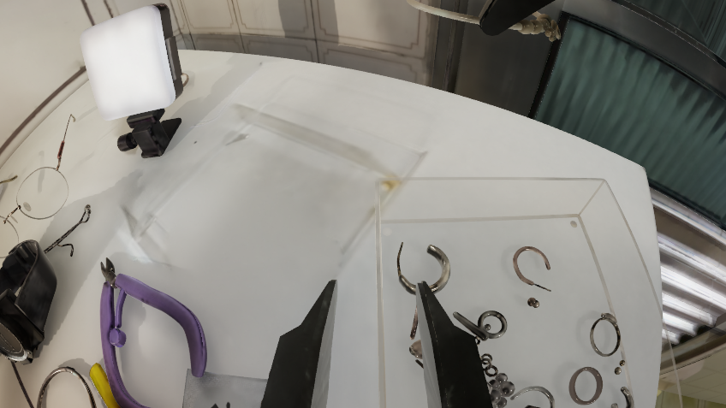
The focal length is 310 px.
The led panel light is located 202 mm from the end effector's fingertips.
The gap from the gripper tips to the wire eyeglasses is around 265 mm.
Along the gripper's pointing direction, the charm bangle at (477, 21) lies ahead of the fingertips by 22 mm.
With respect to the fingers, the surface at (523, 30) is located on the right.
The gripper is lined up with the charm bangle at (477, 21) once it moves 35 mm right and 94 mm up.
Centering the tool tip on the surface at (141, 130) calls for a sideways translation of 166 mm left.
The axial distance from the jaws to the surface at (141, 130) is 88 mm.
